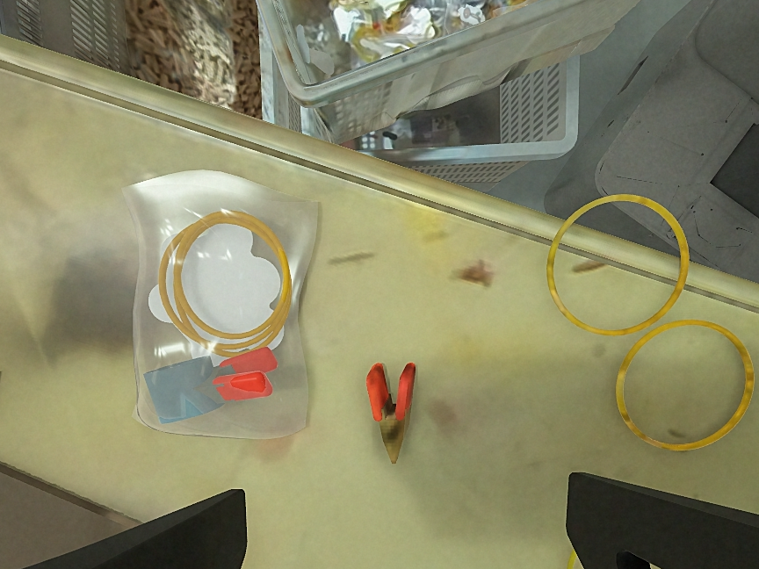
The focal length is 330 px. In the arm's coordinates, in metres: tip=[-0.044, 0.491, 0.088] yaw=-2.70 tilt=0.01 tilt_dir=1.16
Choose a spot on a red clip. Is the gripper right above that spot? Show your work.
Red clip: at (393, 435)
Going straight down, the gripper lands at: (397, 424)
Error right in the picture ≈ -0.002 m
Error up in the picture ≈ -0.004 m
Picture right, in the arm's axes = (cos(yaw), sin(yaw)) = (cos(-2.70), sin(-2.70)) = (-0.904, -0.427)
Picture up, in the arm's axes = (-sin(yaw), cos(yaw)) = (0.427, -0.904)
Move = error right * picture right + error up * picture up = -0.002 * (-0.904, -0.427) + (-0.004) * (0.427, -0.904) = (0.000, 0.004) m
New position = tip + move = (-0.044, 0.491) + (0.000, 0.004) = (-0.044, 0.495) m
Distance to move = sqrt(0.000^2 + 0.004^2) = 0.004 m
Lined up (within 0.02 m)? 0.004 < 0.02, so yes
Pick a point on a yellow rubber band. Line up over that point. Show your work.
Yellow rubber band: at (622, 373)
Going straight down, the gripper lands at: (397, 424)
Error right in the picture ≈ 0.078 m
Error up in the picture ≈ 0.017 m
Picture right, in the arm's axes = (cos(yaw), sin(yaw)) = (cos(-2.70), sin(-2.70)) = (-0.904, -0.427)
Picture up, in the arm's axes = (-sin(yaw), cos(yaw)) = (0.427, -0.904)
Move = error right * picture right + error up * picture up = 0.078 * (-0.904, -0.427) + 0.017 * (0.427, -0.904) = (-0.063, -0.049) m
New position = tip + move = (-0.044, 0.491) + (-0.063, -0.049) = (-0.107, 0.442) m
Distance to move = sqrt((-0.063)^2 + (-0.049)^2) = 0.080 m
Already lined up (within 0.02 m)? 0.080 >= 0.02, so no
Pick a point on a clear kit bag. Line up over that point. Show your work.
Clear kit bag: at (244, 361)
Going straight down, the gripper lands at: (397, 424)
Error right in the picture ≈ -0.048 m
Error up in the picture ≈ 0.026 m
Picture right, in the arm's axes = (cos(yaw), sin(yaw)) = (cos(-2.70), sin(-2.70)) = (-0.904, -0.427)
Picture up, in the arm's axes = (-sin(yaw), cos(yaw)) = (0.427, -0.904)
Move = error right * picture right + error up * picture up = -0.048 * (-0.904, -0.427) + 0.026 * (0.427, -0.904) = (0.054, -0.003) m
New position = tip + move = (-0.044, 0.491) + (0.054, -0.003) = (0.010, 0.488) m
Distance to move = sqrt(0.054^2 + (-0.003)^2) = 0.054 m
Already lined up (within 0.02 m)? 0.054 >= 0.02, so no
